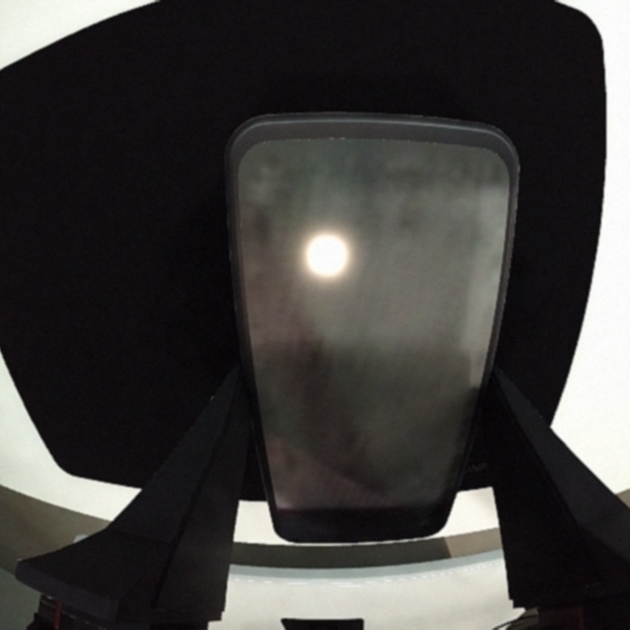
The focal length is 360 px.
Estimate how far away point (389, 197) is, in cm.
8.2
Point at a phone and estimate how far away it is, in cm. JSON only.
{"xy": [414, 225], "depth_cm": 8.4}
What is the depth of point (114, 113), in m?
0.116
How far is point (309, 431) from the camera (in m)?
0.108
